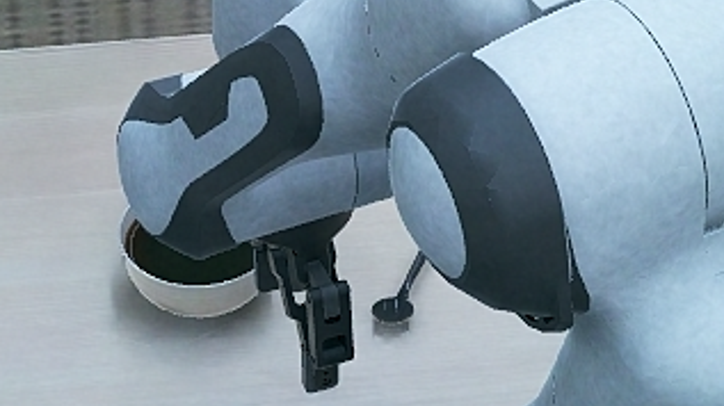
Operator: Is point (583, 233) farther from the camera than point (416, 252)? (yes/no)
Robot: no
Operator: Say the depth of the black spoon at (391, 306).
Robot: 2.10 m
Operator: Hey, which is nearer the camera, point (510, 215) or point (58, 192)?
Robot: point (510, 215)
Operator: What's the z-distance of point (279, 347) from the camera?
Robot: 2.08 m
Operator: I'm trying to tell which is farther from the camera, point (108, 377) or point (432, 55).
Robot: point (108, 377)
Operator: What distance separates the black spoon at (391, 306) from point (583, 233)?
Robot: 0.93 m
